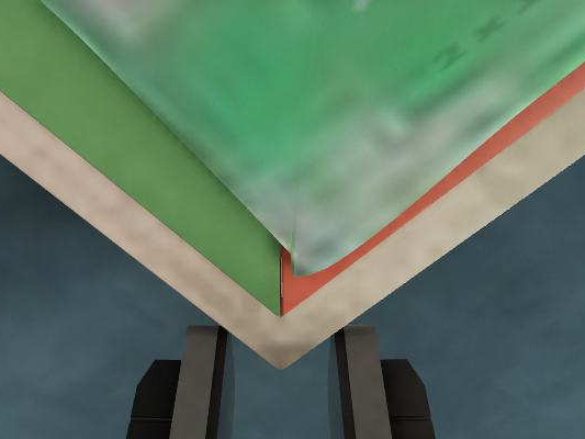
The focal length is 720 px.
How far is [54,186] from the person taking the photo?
0.101m

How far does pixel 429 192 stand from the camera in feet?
0.323

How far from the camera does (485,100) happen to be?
0.086 meters

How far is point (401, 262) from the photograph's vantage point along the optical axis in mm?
105

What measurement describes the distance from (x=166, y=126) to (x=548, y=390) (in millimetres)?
165

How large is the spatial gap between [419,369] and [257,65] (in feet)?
0.454

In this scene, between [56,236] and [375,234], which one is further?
[56,236]

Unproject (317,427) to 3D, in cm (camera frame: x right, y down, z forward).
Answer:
(0.7, 6.1, 21.1)

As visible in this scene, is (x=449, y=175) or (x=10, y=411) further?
(x=10, y=411)

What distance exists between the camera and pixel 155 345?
0.603ft

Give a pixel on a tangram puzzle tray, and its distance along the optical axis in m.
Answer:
(188,273), 0.107 m

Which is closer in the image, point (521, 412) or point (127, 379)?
point (127, 379)

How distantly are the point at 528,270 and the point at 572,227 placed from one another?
0.016 m

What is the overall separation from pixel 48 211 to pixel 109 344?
0.042 m

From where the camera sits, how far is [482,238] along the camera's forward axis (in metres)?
0.179

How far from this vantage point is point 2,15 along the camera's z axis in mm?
88

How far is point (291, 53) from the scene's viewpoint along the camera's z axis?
3.28 inches

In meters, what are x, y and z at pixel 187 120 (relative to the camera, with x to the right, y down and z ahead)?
(-0.013, -0.012, 0.090)
